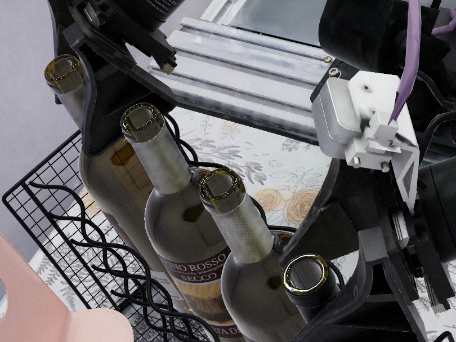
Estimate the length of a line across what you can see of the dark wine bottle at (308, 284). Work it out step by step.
True size ≈ 3.0 cm
Endpoints: (289, 298), (331, 269)
Size in the image = √((331 − 289)² + (298 − 269)²) = 51 px
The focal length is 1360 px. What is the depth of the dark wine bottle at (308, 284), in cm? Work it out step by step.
Depth = focal length × true size ÷ size in the image = 1360 × 3.0 ÷ 51 = 80.0 cm
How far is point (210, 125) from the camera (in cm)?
132.4
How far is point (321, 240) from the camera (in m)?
0.851
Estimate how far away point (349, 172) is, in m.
0.810
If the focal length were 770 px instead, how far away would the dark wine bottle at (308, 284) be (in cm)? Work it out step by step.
Depth = focal length × true size ÷ size in the image = 770 × 3.0 ÷ 51 = 45.3 cm
